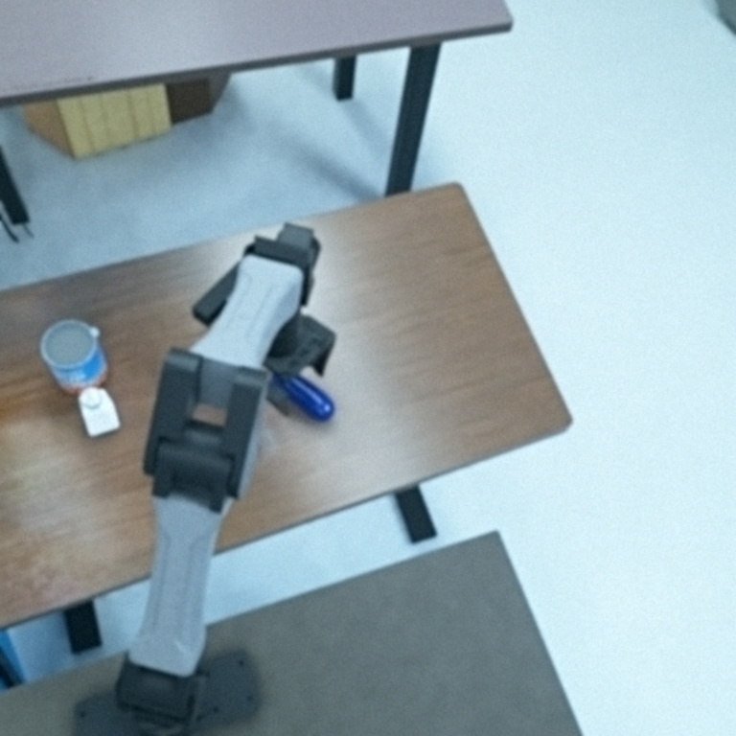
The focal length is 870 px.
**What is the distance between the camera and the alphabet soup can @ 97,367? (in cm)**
114.2

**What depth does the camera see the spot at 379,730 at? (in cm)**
100.6

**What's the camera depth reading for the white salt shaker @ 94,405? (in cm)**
109.2

